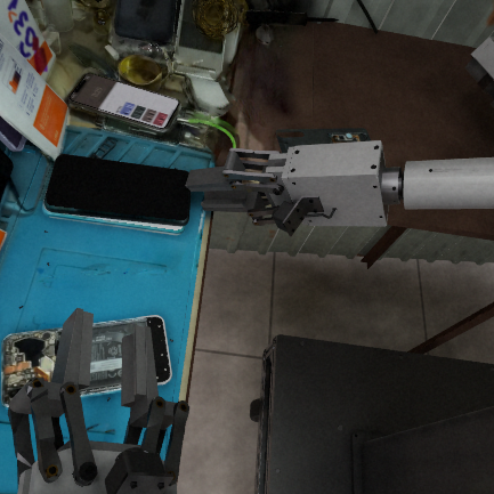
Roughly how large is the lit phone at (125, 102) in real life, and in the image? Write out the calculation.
Actual span ≈ 14.2 cm
Endpoints: (74, 86), (175, 118)
Apparent span = √((175 − 74)² + (118 − 86)²) = 106 px
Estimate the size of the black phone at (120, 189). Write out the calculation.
Actual span ≈ 16.0 cm
Endpoints: (49, 182), (190, 197)
Apparent span = √((190 − 49)² + (197 − 182)²) = 142 px
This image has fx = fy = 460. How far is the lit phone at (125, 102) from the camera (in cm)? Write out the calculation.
Distance = focal length × actual span / apparent span = 460 × 14.2 / 106 = 61.6 cm
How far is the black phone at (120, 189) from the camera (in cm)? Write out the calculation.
Distance = focal length × actual span / apparent span = 460 × 16.0 / 142 = 51.8 cm
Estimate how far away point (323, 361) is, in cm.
102.2
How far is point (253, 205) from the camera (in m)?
0.532
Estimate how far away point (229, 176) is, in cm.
47.5
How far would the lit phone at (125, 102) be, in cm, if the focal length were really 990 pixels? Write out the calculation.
Distance = focal length × actual span / apparent span = 990 × 14.2 / 106 = 132.6 cm
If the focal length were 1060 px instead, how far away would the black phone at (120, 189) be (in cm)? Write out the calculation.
Distance = focal length × actual span / apparent span = 1060 × 16.0 / 142 = 119.4 cm
